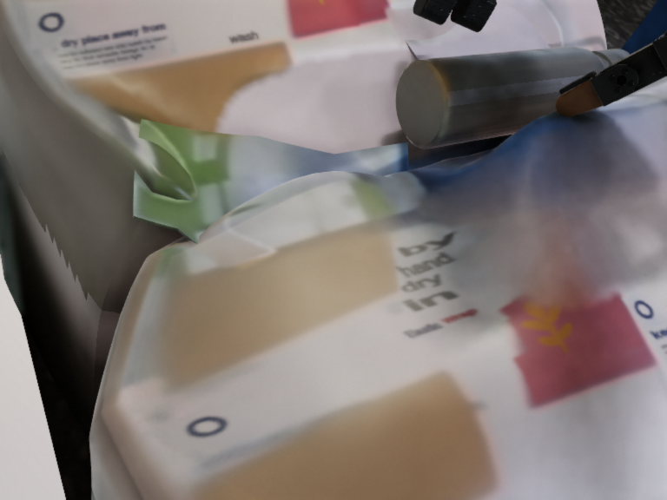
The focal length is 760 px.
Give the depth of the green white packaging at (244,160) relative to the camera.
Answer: about 47.7 cm
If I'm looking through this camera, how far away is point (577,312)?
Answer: about 42.0 cm
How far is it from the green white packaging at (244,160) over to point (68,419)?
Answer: about 42.9 cm
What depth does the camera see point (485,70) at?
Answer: about 51.2 cm
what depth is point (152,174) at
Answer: about 42.5 cm
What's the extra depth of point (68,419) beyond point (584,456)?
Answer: about 37.9 cm
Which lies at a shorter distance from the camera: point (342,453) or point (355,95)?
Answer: point (342,453)
